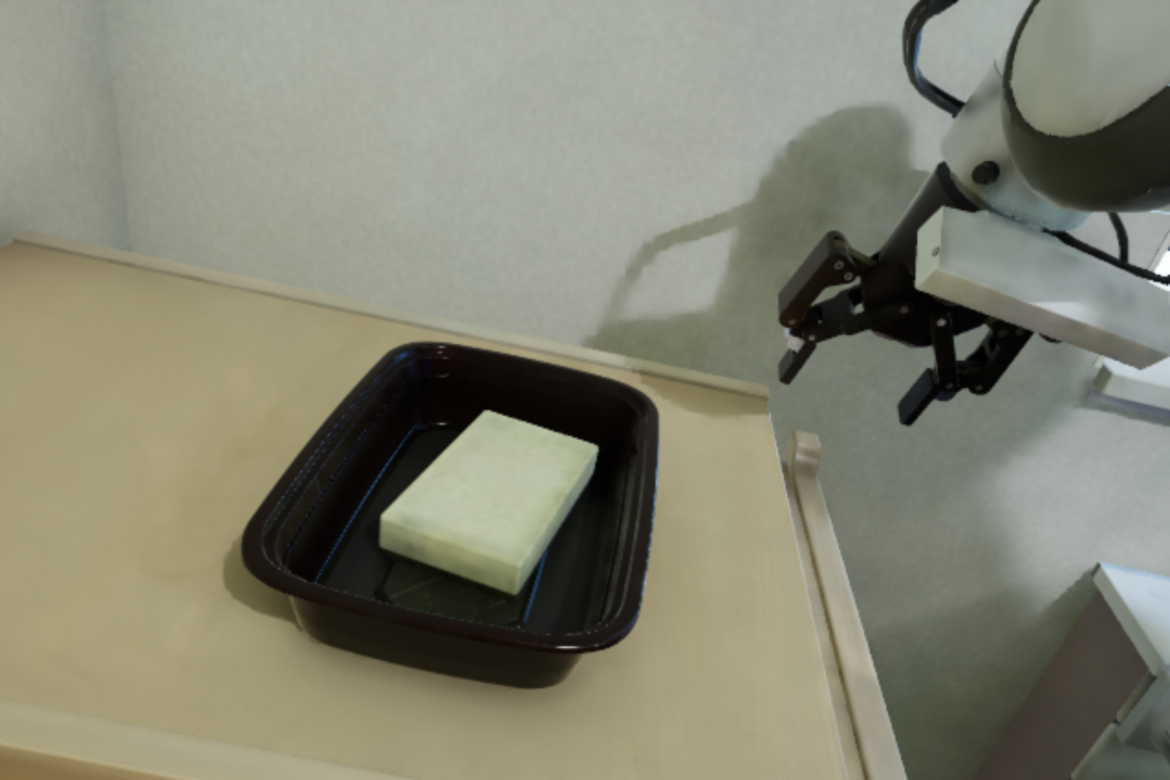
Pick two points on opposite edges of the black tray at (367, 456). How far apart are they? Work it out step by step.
True size ~ 15.0 cm
Opposite edges: (282, 475), (649, 549)
Size in pixels = sqrt((649 - 282)**2 + (549 - 475)**2) = 374 px
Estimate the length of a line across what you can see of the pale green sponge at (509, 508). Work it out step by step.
True size ~ 7.0 cm
Opposite edges: (419, 476), (561, 526)
Size in pixels = sqrt((561 - 419)**2 + (526 - 476)**2) = 151 px
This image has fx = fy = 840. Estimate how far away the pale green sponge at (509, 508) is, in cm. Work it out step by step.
Depth = focal length * true size / size in pixels = 840 * 7.0 / 151 = 38.9 cm
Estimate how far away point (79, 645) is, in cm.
30.2
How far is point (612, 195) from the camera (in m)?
0.629
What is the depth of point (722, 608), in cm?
38.8
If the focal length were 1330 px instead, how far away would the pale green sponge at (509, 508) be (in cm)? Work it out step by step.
Depth = focal length * true size / size in pixels = 1330 * 7.0 / 151 = 61.7 cm
